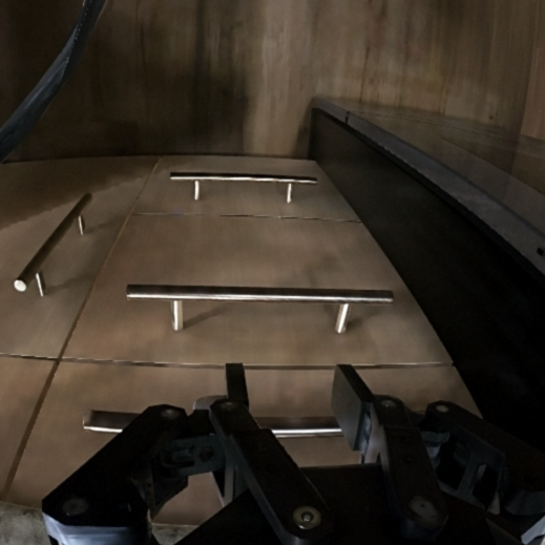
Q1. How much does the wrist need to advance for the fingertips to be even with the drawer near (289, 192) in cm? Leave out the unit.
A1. 41.4

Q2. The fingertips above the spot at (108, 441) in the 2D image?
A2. yes

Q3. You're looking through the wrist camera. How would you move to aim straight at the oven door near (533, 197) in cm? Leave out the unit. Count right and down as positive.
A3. 23.0, -9.6

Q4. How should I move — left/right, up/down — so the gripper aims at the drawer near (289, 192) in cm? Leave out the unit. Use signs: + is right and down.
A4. 7.0, -9.3

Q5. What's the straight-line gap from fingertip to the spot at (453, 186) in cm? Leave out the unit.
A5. 24.9

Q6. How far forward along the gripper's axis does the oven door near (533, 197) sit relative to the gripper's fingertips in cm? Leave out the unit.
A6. 10.9

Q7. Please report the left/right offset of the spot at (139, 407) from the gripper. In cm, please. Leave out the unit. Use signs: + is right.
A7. -8.1

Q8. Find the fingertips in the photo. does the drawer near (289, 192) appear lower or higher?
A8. higher

